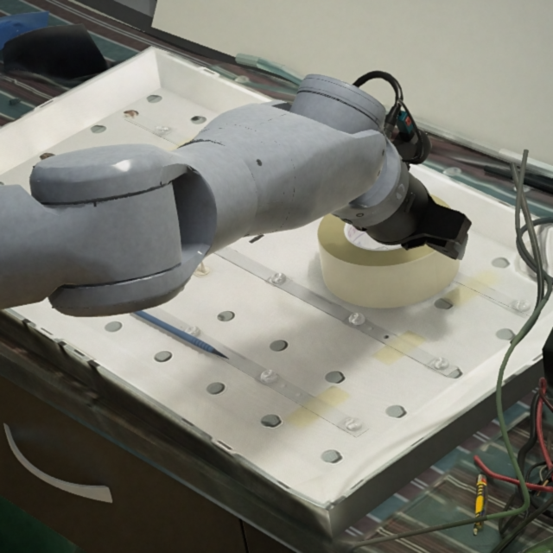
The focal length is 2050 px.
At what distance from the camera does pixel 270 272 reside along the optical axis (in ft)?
6.61

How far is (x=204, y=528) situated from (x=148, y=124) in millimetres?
565

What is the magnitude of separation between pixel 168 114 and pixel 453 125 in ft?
1.07

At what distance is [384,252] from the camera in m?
1.93

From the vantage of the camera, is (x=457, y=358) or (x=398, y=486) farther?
(x=457, y=358)

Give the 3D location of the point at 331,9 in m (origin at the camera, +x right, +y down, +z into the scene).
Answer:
(0.061, -0.298, 2.299)

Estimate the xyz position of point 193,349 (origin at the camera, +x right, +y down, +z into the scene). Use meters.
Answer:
(-0.078, 0.069, 1.930)

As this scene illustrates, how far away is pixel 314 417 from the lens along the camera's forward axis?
182.2cm

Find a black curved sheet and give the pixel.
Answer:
(63, 50)

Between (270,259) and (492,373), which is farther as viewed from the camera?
(270,259)

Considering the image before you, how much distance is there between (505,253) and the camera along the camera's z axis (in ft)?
6.52

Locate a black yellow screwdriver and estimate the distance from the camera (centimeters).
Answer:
[484,501], 171.3 centimeters

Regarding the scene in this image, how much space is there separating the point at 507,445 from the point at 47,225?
0.44 meters

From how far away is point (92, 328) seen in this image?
1977 millimetres

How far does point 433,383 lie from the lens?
6.040 feet

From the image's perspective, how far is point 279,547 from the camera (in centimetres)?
179.5

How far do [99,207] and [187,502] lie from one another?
0.53m

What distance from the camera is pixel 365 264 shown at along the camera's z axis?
1.92 metres

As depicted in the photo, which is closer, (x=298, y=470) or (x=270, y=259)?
(x=298, y=470)
